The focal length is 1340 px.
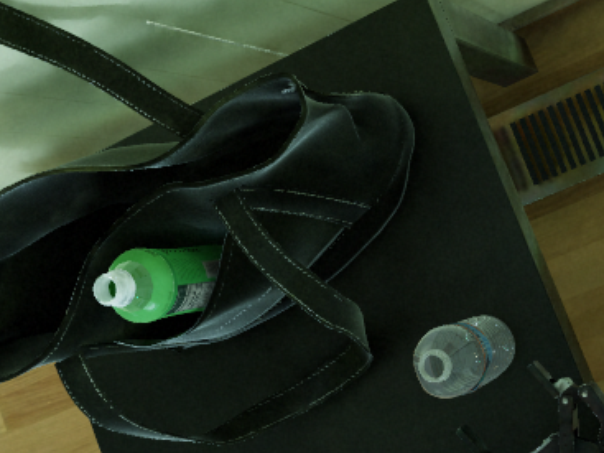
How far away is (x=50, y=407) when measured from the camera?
82.31 inches

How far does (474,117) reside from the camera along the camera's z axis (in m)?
1.354

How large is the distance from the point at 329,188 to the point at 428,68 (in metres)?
0.181

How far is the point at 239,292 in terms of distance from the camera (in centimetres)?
125.1

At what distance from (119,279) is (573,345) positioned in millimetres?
482

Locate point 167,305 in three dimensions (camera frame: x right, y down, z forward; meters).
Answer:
(-0.117, 0.068, 1.161)

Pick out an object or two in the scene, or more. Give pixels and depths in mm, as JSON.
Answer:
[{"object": "clear plastic water bottle", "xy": [468, 354], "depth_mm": 1192}, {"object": "green bottle", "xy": [137, 290], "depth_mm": 1142}, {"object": "black tote bag", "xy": [22, 247], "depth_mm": 1346}]

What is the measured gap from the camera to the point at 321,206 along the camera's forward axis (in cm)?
129.8

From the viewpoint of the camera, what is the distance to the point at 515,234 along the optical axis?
1339 millimetres

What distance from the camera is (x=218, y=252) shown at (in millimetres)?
1269

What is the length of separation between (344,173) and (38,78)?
12.32 inches

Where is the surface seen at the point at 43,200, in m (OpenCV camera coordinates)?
(-0.247, -0.025, 1.289)

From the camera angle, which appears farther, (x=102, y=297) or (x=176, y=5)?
(x=176, y=5)

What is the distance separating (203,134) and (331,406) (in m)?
0.400

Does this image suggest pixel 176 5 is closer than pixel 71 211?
Yes

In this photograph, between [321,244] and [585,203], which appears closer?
[321,244]

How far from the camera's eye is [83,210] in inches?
54.12

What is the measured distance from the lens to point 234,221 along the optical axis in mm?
1162
